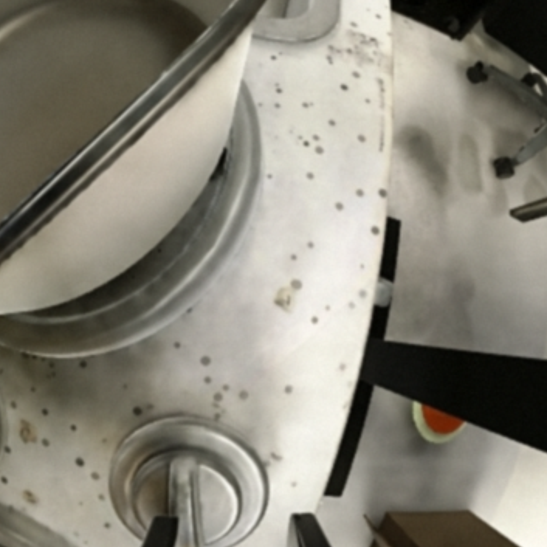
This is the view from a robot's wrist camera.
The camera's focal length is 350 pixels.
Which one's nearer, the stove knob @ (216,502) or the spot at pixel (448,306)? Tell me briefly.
The stove knob @ (216,502), by the look of it.
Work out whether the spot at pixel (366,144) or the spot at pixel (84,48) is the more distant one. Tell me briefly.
I think the spot at pixel (366,144).
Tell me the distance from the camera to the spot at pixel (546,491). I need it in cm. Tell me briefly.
77.2 centimeters from the camera.
